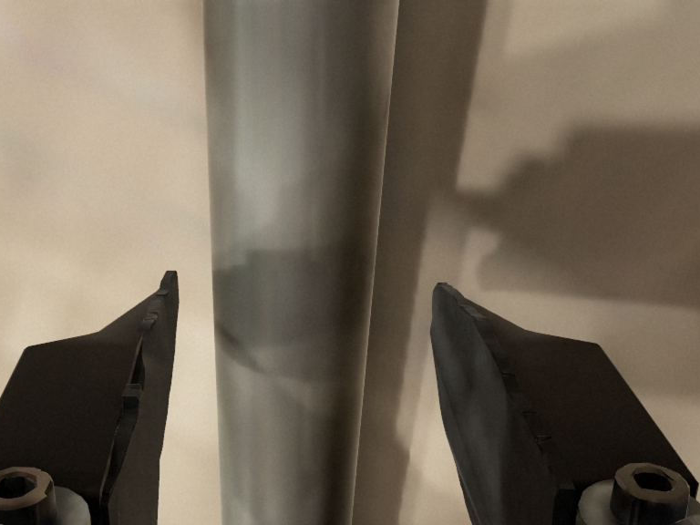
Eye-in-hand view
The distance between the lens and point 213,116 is 11.1cm.
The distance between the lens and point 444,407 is 11.9cm.
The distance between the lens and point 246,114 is 10.6cm.
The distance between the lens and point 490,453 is 9.6cm.
